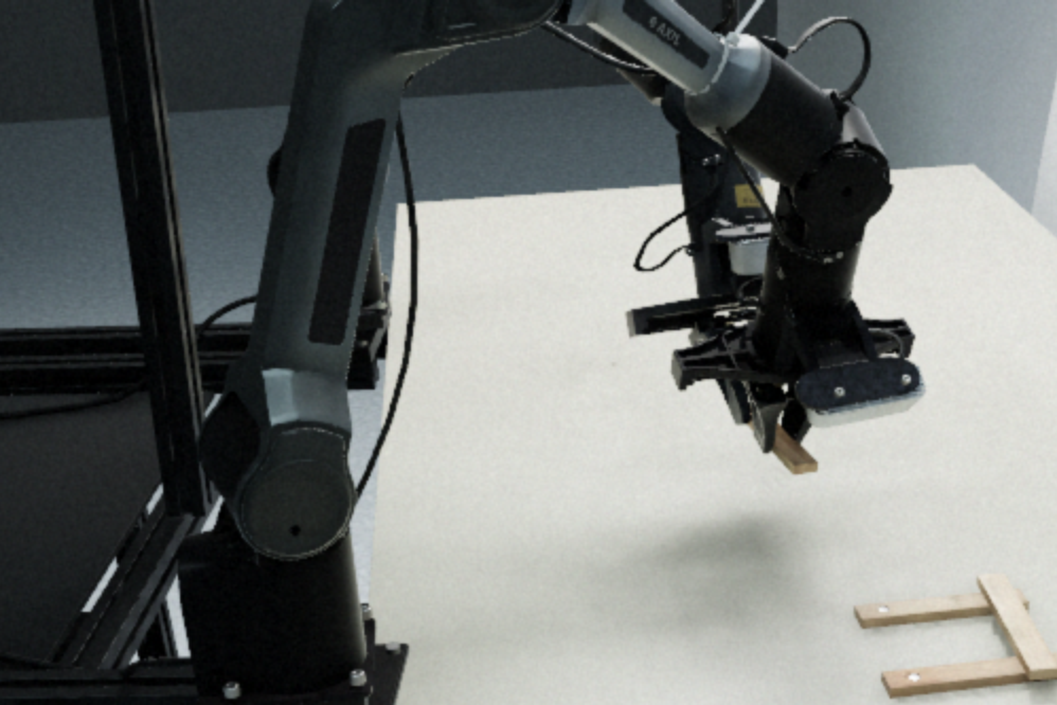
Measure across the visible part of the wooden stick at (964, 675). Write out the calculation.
Actual size ≈ 8.5 cm
Edge pixels: (883, 685), (1023, 669)
Apparent size = √((1023 − 883)² + (685 − 669)²) = 141 px
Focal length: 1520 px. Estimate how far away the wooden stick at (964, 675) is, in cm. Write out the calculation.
Depth = focal length × actual size ÷ apparent size = 1520 × 8.5 ÷ 141 = 91.6 cm
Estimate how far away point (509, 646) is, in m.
0.955
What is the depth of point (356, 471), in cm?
285.0
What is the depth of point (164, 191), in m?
1.030
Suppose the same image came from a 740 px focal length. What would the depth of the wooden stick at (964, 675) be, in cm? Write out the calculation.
Depth = focal length × actual size ÷ apparent size = 740 × 8.5 ÷ 141 = 44.6 cm
